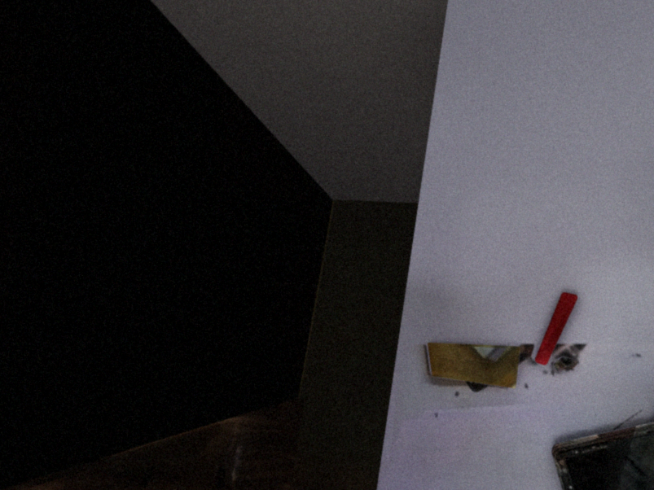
What's the camera depth reading for the red bar at 559,319? I need it in meters. Reply in plain English.
Looks like 0.602 meters.
Range to the spot at 550,347? I need it in meters. Reply in plain English.
Somewhere near 0.597 meters.
Less than 0.8 meters from the camera: is that where the spot at 515,381 is?
yes
Along the viewing direction, how far away is the spot at 622,451? I need it in meters. Reply in plain English.
The depth is 0.547 meters.
Is the spot at 476,345 less than 1 meter from the camera?
yes
How far would I have to move to get from the red bar at 559,319 to the spot at 629,489 in a straight line? I need it in meters. Reply in plain English.
Straight line: 0.158 meters.
In this photo, does the spot at 629,489 lie less than 1 meter from the point the shot was taken from?
yes
